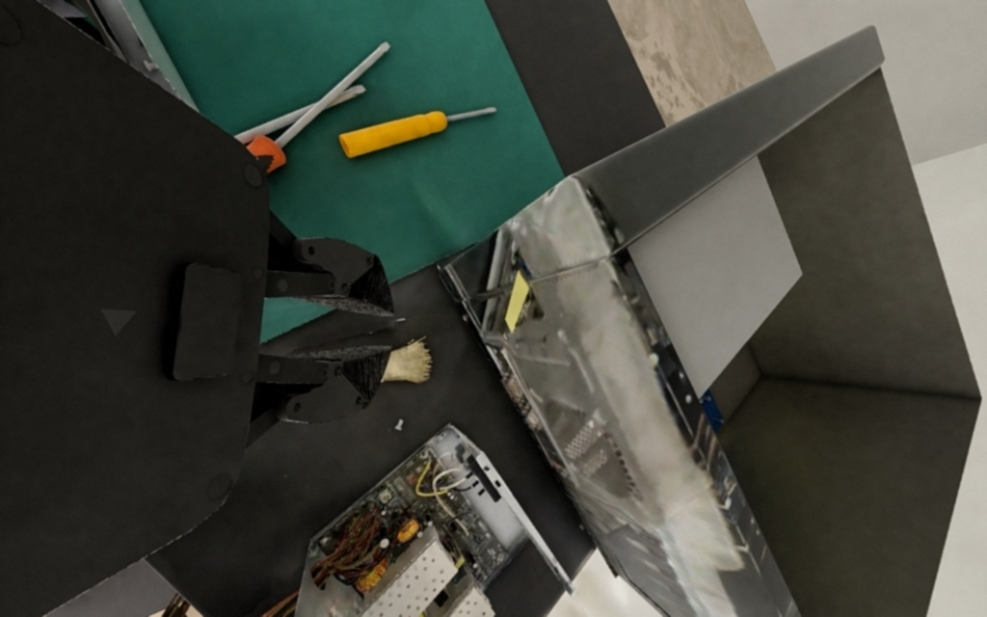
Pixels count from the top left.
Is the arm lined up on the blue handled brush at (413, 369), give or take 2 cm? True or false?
False.
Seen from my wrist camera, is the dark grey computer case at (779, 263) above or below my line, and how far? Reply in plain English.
Moving 4.4 cm up aligns it.
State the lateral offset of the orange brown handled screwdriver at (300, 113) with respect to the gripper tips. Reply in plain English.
Maybe 9.4 cm to the left.
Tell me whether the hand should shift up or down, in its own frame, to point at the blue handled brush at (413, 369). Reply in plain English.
It's down in the gripper's frame.
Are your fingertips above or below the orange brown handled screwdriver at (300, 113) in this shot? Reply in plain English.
In the shot, the fingertips are below the orange brown handled screwdriver at (300, 113).
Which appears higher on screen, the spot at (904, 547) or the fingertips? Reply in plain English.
In the frame, the fingertips appear higher than the spot at (904, 547).
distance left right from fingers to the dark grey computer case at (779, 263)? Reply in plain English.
I'd say 25.8 cm to the right.
